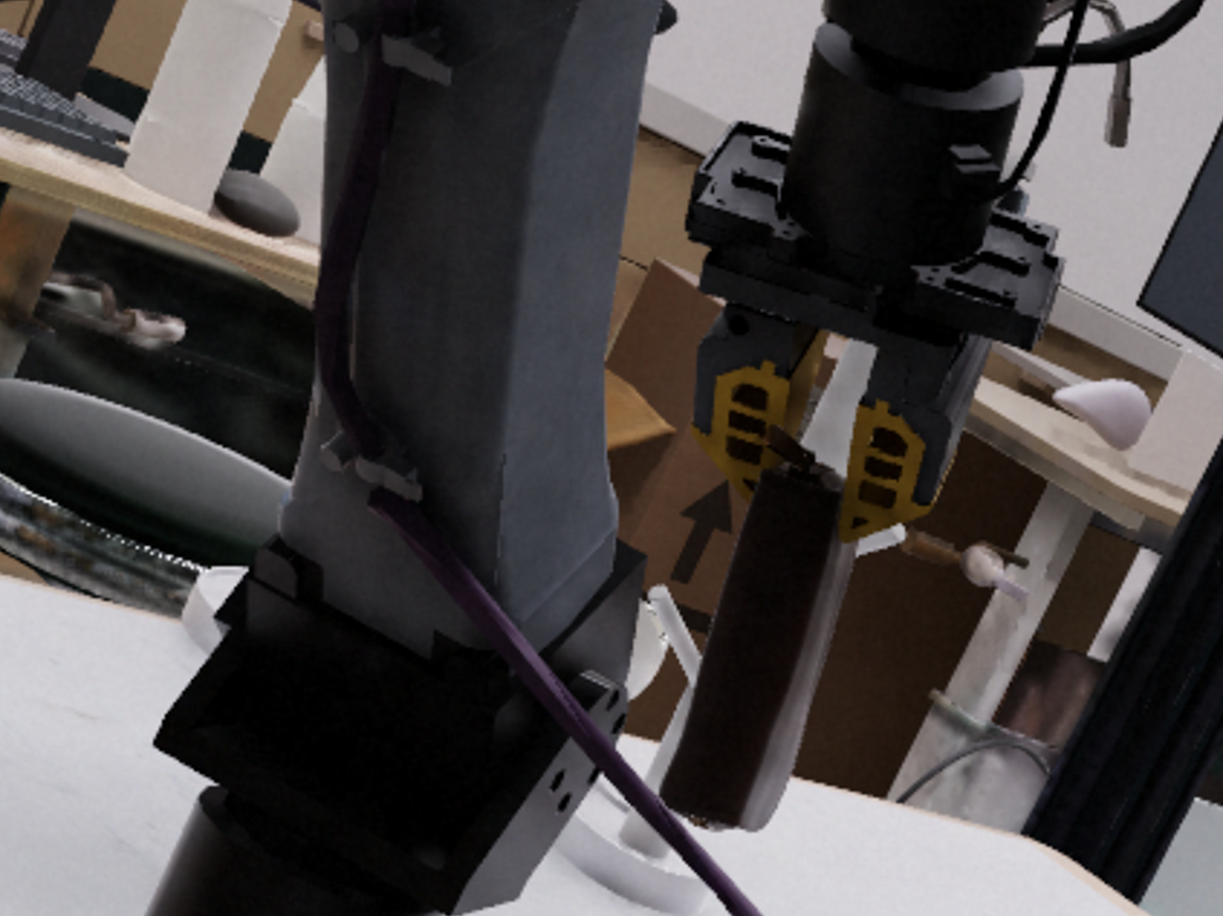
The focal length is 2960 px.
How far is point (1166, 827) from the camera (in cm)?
233.3
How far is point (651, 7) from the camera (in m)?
0.554
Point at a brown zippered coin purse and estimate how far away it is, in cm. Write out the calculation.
Position in the image: (802, 553)
Opposite edges: (710, 831), (821, 462)
Size in pixels = √((821 - 710)² + (831 - 462)²) = 385 px
Real size ≈ 10.8 cm
Depth = focal length · real size / size in pixels = 2960 · 10.8 / 385 = 83.0 cm
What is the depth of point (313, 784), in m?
0.674
